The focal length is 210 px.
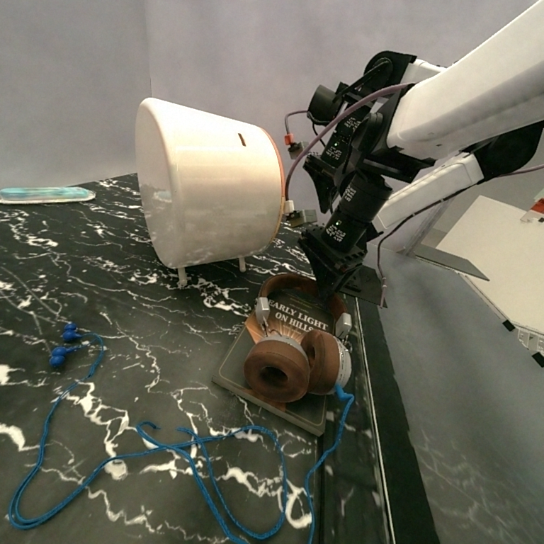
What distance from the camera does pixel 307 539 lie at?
18.5 centimetres

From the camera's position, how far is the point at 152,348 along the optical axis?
0.280 metres

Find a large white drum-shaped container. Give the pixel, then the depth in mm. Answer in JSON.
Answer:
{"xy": [180, 150], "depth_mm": 243}

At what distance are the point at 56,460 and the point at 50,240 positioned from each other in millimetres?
367

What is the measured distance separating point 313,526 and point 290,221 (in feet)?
1.258

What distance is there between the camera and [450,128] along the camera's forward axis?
169mm

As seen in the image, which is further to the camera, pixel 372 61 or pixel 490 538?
pixel 372 61

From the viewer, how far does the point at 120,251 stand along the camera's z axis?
0.410m

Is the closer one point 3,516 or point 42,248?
point 3,516

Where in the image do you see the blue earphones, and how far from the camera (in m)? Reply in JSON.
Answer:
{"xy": [55, 359], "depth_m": 0.228}

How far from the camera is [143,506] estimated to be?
0.579 feet

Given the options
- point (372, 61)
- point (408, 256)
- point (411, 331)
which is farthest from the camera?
point (408, 256)

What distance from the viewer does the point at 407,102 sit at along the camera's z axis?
20.2cm

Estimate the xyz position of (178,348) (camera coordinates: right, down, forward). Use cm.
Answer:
(-12.8, 10.5, 28.8)

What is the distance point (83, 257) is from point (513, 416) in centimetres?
77.2

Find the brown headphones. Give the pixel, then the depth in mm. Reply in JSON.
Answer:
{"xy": [309, 362], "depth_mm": 278}

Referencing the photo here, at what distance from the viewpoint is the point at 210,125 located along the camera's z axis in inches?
10.96

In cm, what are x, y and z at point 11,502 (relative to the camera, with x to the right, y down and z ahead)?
(-19.7, 17.5, 16.0)

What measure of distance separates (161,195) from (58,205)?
378 mm

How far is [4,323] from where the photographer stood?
258 millimetres
